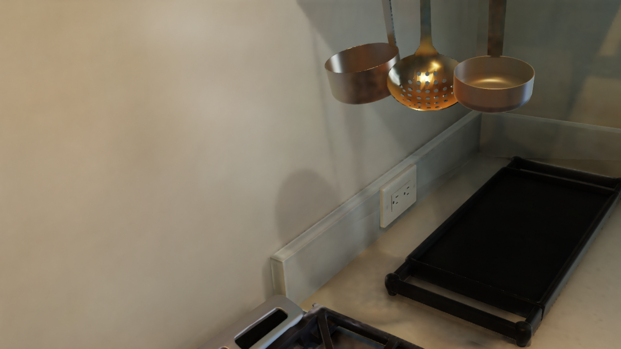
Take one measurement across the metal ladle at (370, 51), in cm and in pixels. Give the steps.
True size ~ 7.1 cm
Edge pixels: (328, 59), (397, 47)
Size in pixels = sqrt((397 - 328)**2 + (59 - 47)**2) = 70 px
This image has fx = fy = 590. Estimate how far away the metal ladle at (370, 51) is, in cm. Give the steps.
Depth = focal length * true size / size in pixels = 590 * 7.1 / 70 = 59.8 cm
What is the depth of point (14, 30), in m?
0.503
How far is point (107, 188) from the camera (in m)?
0.611
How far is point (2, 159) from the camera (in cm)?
51.9
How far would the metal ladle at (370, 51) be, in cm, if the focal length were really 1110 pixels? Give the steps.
Depth = focal length * true size / size in pixels = 1110 * 7.1 / 70 = 112.6 cm
